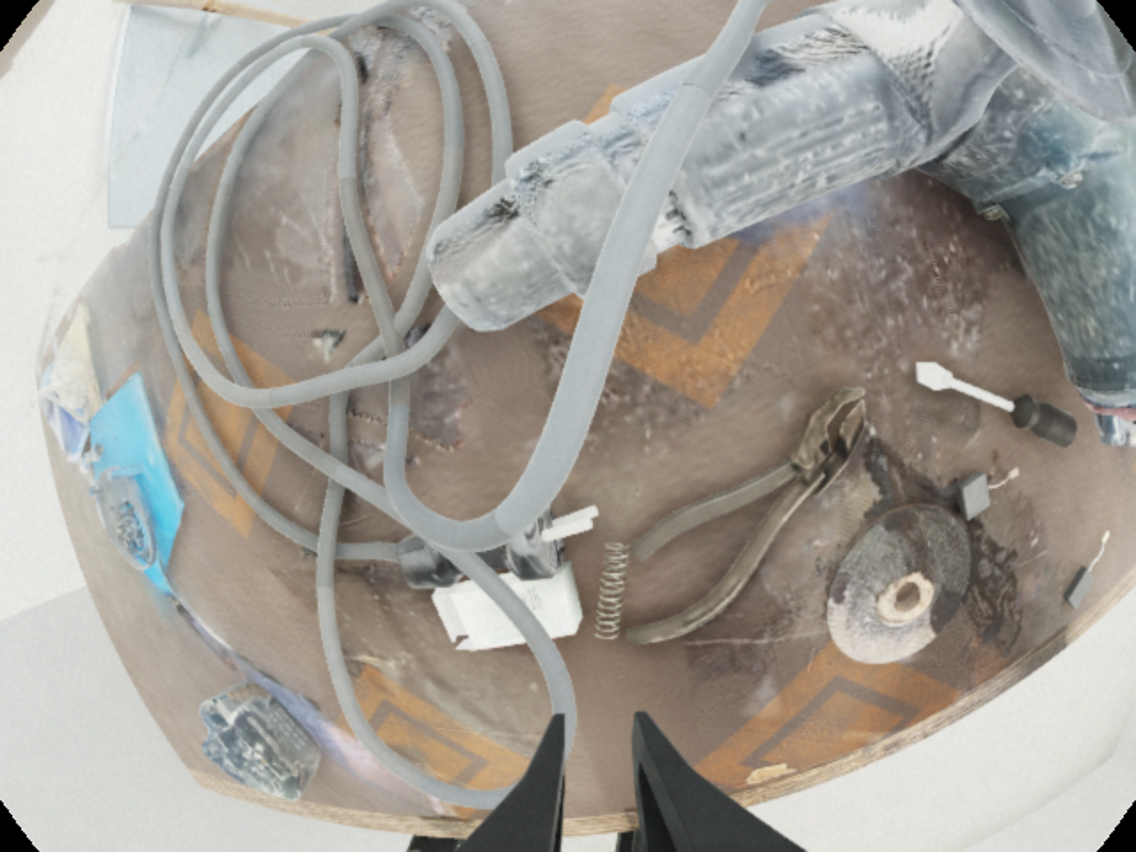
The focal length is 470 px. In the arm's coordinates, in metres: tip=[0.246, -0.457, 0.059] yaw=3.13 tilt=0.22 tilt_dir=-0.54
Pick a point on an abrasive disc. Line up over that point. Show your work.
Abrasive disc: pixel (918, 558)
Spot straight below the gripper: (623, 597)
Offset right in the image ≈ 0.138 m
Offset up in the image ≈ 0.019 m
Image right, in the arm's axes = (cos(yaw), sin(yaw)) = (cos(3.13), sin(3.13)) = (-1.000, 0.012)
Image up, in the arm's axes = (-sin(yaw), cos(yaw)) = (-0.012, -1.000)
Move = offset right × image right + offset up × image up = 0.138 × (-1.000, 0.012) + 0.019 × (-0.012, -1.000) = (-0.138, -0.017) m
Target = tip + move = (0.246, -0.457) + (-0.138, -0.017) = (0.108, -0.474) m
Distance to move = √((-0.138)² + (-0.017)²) = 0.139 m
Already lined up (within 0.02 m)? 0.139 ≥ 0.02, so no
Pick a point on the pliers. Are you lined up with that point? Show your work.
Pliers: pixel (810, 462)
Spot straight below the gripper: (623, 597)
Offset right in the image ≈ 0.073 m
Offset up in the image ≈ 0.065 m
Image right, in the arm's axes = (cos(yaw), sin(yaw)) = (cos(3.13), sin(3.13)) = (-1.000, 0.012)
Image up, in the arm's axes = (-sin(yaw), cos(yaw)) = (-0.012, -1.000)
Move = offset right × image right + offset up × image up = 0.073 × (-1.000, 0.012) + 0.065 × (-0.012, -1.000) = (-0.074, -0.064) m
Target = tip + move = (0.246, -0.457) + (-0.074, -0.064) = (0.172, -0.521) m
Distance to move = √((-0.074)² + (-0.064)²) = 0.098 m
Lined up (within 0.02 m)? 0.098 ≥ 0.02, so no
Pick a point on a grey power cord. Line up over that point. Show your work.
Grey power cord: pixel (524, 538)
Spot straight below the gripper: (623, 597)
Offset right in the image ≈ -0.036 m
Offset up in the image ≈ 0.037 m
Image right, in the arm's axes = (cos(yaw), sin(yaw)) = (cos(3.13), sin(3.13)) = (-1.000, 0.012)
Image up, in the arm's axes = (-sin(yaw), cos(yaw)) = (-0.012, -1.000)
Move = offset right × image right + offset up × image up = -0.036 × (-1.000, 0.012) + 0.037 × (-0.012, -1.000) = (0.036, -0.037) m
Target = tip + move = (0.246, -0.457) + (0.036, -0.037) = (0.282, -0.494) m
Distance to move = √(0.036² + (-0.037)²) = 0.052 m
Already lined up (within 0.02 m)? 0.052 ≥ 0.02, so no
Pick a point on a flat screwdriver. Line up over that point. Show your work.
Flat screwdriver: pixel (1046, 428)
Spot straight below the gripper: (623, 597)
Offset right in the image ≈ 0.201 m
Offset up in the image ≈ 0.081 m
Image right, in the arm's axes = (cos(yaw), sin(yaw)) = (cos(3.13), sin(3.13)) = (-1.000, 0.012)
Image up, in the arm's axes = (-sin(yaw), cos(yaw)) = (-0.012, -1.000)
Move = offset right × image right + offset up × image up = 0.201 × (-1.000, 0.012) + 0.081 × (-0.012, -1.000) = (-0.202, -0.079) m
Target = tip + move = (0.246, -0.457) + (-0.202, -0.079) = (0.044, -0.536) m
Distance to move = √((-0.202)² + (-0.079)²) = 0.217 m
Already lined up (within 0.02 m)? 0.217 ≥ 0.02, so no
